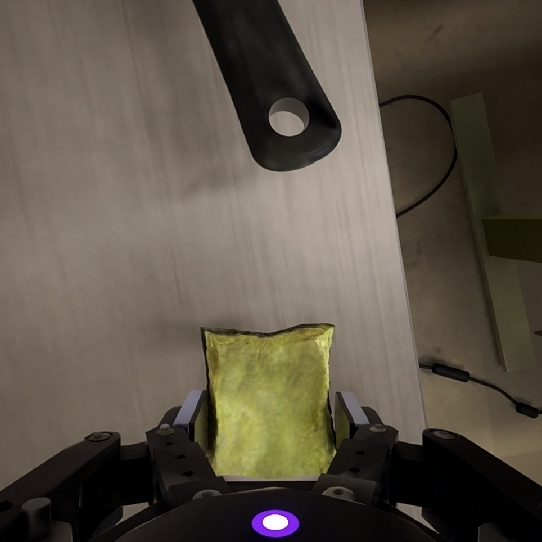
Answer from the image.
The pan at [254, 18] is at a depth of 6 inches.
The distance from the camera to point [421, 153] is 45 inches.
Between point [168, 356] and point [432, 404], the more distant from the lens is point [432, 404].
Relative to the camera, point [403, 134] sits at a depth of 45 inches.
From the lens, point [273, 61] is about 6 inches away.
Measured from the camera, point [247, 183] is 10 inches away.
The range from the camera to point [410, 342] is 10 inches.
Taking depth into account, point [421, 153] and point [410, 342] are 38 inches apart.
